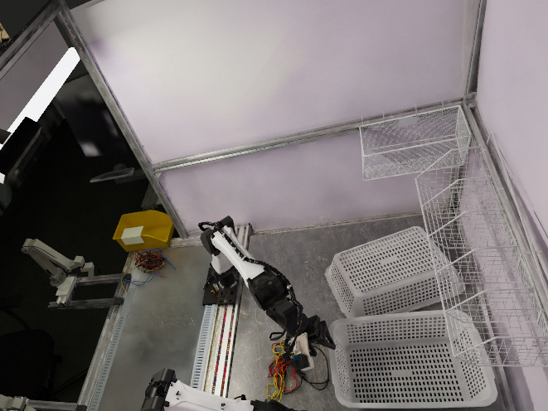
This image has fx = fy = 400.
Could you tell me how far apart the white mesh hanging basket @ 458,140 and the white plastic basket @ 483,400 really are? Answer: 74 cm.
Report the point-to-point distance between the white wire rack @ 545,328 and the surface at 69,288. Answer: 161 cm.
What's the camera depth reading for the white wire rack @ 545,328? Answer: 89 cm.
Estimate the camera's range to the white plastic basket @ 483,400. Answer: 99 cm.
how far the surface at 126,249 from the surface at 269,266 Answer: 99 cm.
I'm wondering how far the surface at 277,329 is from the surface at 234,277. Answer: 27 cm.
